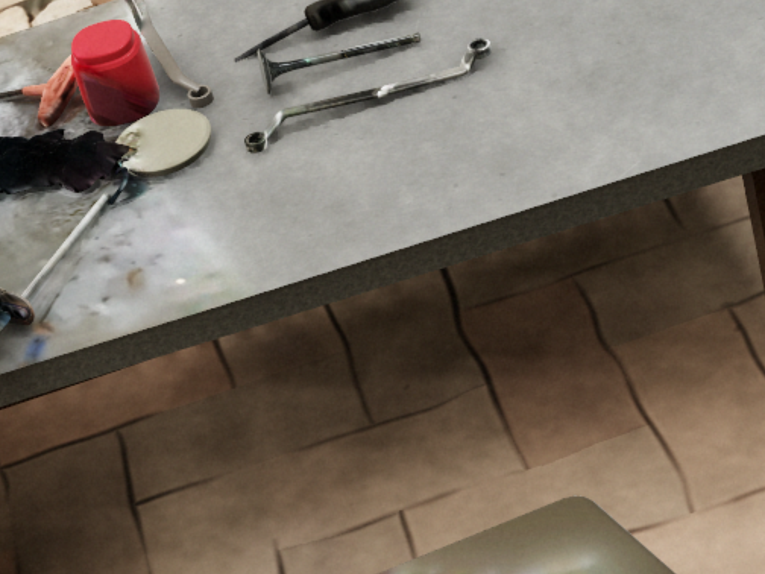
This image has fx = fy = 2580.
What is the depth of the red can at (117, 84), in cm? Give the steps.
True span: about 9.1 cm
Edges: (97, 22), (130, 122)
Span in the image = sqrt((130 - 97)^2 + (122 - 22)^2) = 105 px
Distance = focal length * true span / span in the image = 2580 * 9.1 / 105 = 223.6 cm
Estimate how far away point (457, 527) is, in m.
2.142
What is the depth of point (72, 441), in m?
2.380
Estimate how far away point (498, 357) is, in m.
2.307
